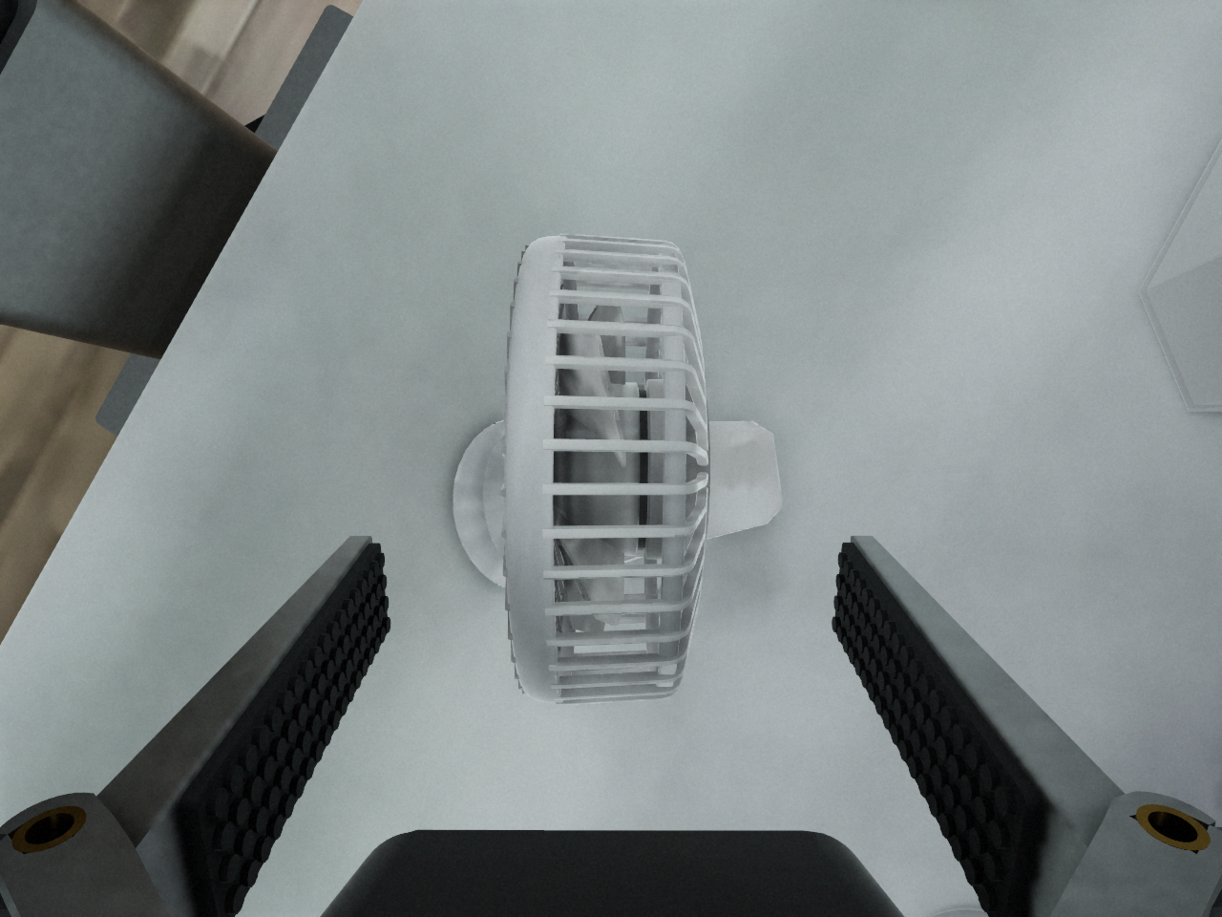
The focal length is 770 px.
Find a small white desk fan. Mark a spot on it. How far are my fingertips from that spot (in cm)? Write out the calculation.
Where the fingertips would meet: pixel (611, 554), depth ≈ 17.4 cm
Small white desk fan: pixel (604, 504), depth ≈ 20.8 cm
Forward = object depth - fingertip depth = 20.8 - 17.4 = 3.4 cm
Right of the fingertips ≈ -0.2 cm
Down from the fingertips ≈ -0.9 cm
Straight-line distance = √(forward² + right² + down²) = √(3.4² + (-0.2)² + (-0.9)²) = 3.5 cm
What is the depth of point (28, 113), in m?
0.303
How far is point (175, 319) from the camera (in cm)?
43.0
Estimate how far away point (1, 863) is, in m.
0.071
